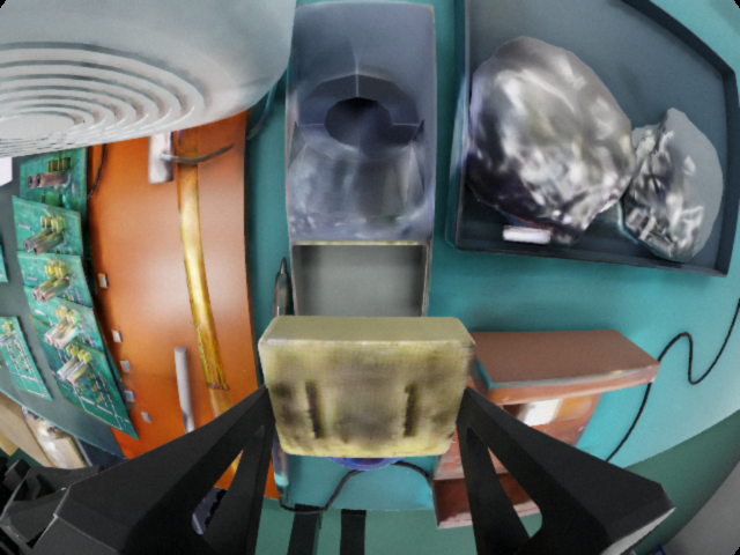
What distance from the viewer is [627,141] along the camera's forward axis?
134mm

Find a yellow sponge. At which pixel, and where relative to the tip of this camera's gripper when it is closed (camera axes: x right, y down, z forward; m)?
(334, 379), offset (-0.010, -0.011, -0.009)

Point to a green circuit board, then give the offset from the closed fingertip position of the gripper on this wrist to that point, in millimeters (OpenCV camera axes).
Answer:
(32, 275), offset (-317, -45, 71)

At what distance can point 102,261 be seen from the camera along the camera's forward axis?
0.609 feet

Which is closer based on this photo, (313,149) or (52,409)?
(313,149)

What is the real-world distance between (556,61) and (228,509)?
0.25m

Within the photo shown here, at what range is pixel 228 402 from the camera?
0.22m

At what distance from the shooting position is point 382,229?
145 millimetres

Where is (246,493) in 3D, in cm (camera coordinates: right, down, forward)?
(-3.7, 6.5, 7.5)

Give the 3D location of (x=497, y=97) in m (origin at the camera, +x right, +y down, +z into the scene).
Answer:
(0.066, -0.093, 0.136)

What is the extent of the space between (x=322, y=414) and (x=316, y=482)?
0.737 feet

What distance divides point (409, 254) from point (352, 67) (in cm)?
11.3

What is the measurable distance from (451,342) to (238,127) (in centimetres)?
16.5

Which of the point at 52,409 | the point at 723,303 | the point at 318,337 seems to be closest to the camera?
the point at 318,337

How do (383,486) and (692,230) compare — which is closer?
(692,230)

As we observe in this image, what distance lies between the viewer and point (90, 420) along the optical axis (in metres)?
0.25

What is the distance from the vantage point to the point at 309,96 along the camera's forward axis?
0.10m

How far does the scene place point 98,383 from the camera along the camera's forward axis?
0.21 meters

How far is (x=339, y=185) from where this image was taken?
13.5 centimetres
